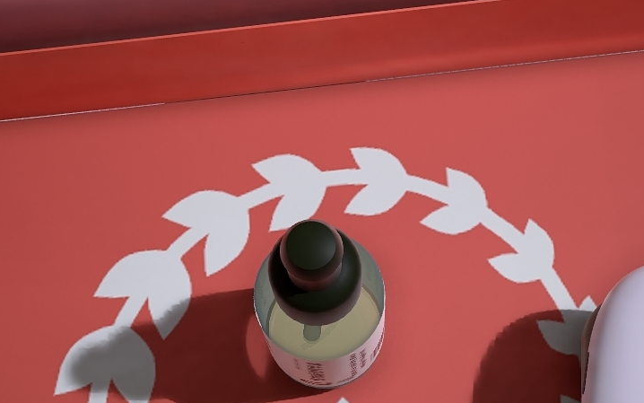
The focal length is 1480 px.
Operator: Distance of the spot at (424, 223) from camera < 10 in? (yes/no)
Robot: No.
Operator: Camera-to-spot at (570, 214) range? Tell me briefly.
Robot: Maybe 14.0 in.
Operator: What distance is there between the spot at (240, 141) and the spot at (22, 308)? Tell me briefly.
Robot: Somewhere around 2.6 in.
Operator: Tell me the distance from the camera to the spot at (361, 16). Answer in a sentence.
Robot: The spot at (361, 16) sits about 13.4 in away.
Operator: Where along the depth axis is the spot at (61, 353), counting from the camera? Tell me briefly.
Robot: Close to 13.9 in.
Operator: How far does the spot at (6, 75) lie from the point of view of this shot? Tell me briefly.
Robot: 13.8 in.
Operator: Looking at this photo, what's the depth of the spot at (22, 308)? Tell me briefly.
Robot: 14.0 in or so.
Operator: Find the distance between the spot at (424, 223) and the spot at (361, 16). Tell me briefly.
Robot: 2.1 in or so.
